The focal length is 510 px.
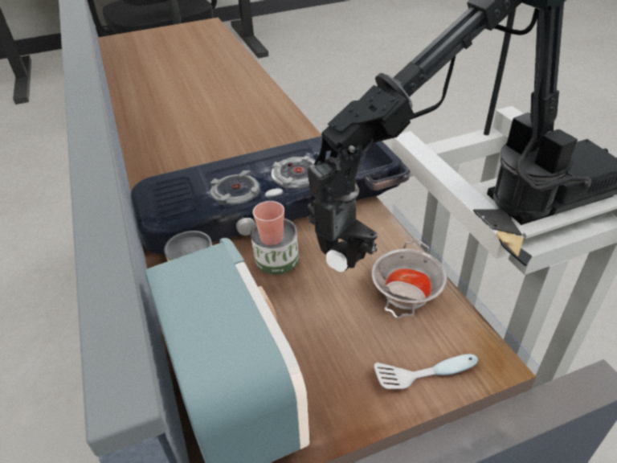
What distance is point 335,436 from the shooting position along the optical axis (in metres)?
0.547

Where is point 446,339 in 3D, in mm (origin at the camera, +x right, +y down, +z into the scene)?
(172, 135, 636)

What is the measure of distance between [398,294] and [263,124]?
53.7cm

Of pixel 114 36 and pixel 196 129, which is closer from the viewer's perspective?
pixel 196 129

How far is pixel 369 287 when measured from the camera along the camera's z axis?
2.323ft

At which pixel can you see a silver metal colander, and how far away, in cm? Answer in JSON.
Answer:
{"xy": [392, 258], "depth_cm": 70.9}

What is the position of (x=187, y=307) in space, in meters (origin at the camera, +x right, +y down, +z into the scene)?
(-0.115, 0.072, 0.486)

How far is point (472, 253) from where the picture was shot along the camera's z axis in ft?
4.209

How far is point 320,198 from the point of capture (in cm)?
56.3

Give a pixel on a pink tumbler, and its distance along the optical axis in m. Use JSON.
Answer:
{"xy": [264, 218], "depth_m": 0.722}

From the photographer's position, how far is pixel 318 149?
2.947 ft

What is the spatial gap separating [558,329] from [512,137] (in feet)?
1.640

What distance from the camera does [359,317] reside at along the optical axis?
669 mm

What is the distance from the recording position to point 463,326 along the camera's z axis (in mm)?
650

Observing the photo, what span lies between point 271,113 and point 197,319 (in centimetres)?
71.2

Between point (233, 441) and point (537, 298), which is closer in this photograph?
point (233, 441)

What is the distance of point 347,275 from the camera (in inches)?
28.64

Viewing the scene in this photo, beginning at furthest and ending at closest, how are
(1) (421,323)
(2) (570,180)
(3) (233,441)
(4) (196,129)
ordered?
(4) (196,129) → (2) (570,180) → (1) (421,323) → (3) (233,441)

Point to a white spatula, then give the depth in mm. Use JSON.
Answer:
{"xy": [457, 363], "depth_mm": 597}

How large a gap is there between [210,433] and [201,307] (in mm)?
116
